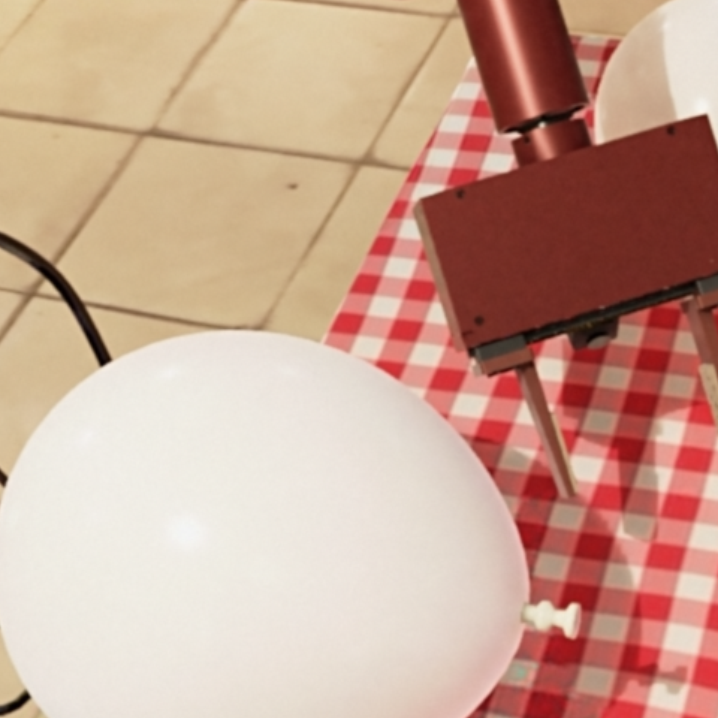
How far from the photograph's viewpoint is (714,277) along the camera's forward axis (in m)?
0.915

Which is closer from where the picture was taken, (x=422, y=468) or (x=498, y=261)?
(x=422, y=468)

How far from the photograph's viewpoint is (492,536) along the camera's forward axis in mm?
831

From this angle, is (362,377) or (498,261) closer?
(362,377)

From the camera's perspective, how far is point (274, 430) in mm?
805

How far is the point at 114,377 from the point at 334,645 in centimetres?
15.7

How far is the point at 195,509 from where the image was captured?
78.9cm

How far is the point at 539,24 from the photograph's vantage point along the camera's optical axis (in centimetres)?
91.3

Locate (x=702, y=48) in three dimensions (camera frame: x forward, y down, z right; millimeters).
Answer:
(1036, -164, 181)

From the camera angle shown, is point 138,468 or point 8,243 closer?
point 138,468

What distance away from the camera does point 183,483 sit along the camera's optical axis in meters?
0.793

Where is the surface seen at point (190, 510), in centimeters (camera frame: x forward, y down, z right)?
(78.9, 6.1, -6.8)

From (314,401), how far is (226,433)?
0.136ft

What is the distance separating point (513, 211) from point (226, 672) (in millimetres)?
262

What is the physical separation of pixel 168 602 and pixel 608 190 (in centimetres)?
29.0

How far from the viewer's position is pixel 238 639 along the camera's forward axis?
783 millimetres

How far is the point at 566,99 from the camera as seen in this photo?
0.913 m
